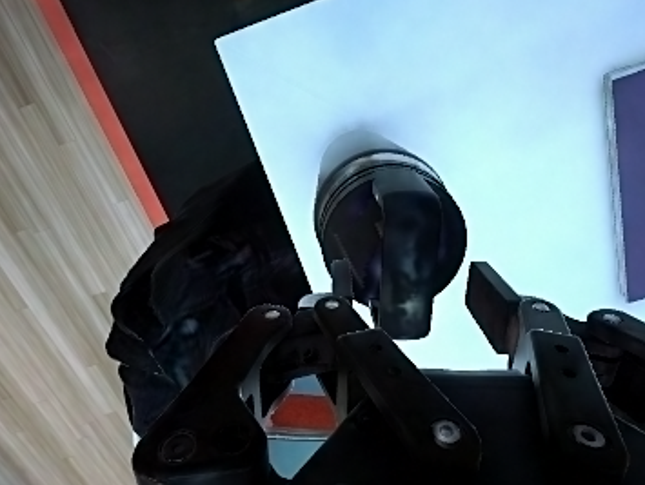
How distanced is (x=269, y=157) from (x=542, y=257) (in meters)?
0.344

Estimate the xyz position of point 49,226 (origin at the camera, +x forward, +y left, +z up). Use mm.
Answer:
(1224, 880, 53)

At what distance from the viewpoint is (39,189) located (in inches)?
46.52

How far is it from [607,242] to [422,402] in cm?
48.7

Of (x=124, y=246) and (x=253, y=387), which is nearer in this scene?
(x=253, y=387)

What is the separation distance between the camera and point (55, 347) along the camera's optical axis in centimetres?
139.6

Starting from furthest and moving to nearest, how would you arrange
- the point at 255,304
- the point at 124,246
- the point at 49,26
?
the point at 124,246 → the point at 49,26 → the point at 255,304

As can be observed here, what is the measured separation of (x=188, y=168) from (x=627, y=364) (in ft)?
3.880

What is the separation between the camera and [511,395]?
0.084 metres

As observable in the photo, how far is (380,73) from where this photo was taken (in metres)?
0.378

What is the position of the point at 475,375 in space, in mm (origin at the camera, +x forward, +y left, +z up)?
(91, -38, -33)

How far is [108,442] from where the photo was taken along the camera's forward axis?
1562mm

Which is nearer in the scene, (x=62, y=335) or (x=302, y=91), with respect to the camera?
(x=302, y=91)

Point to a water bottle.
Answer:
(342, 168)

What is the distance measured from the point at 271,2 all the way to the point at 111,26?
1.437 feet

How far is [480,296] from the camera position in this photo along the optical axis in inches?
5.78

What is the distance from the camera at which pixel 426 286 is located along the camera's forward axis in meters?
0.153

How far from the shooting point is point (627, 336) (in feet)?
0.335
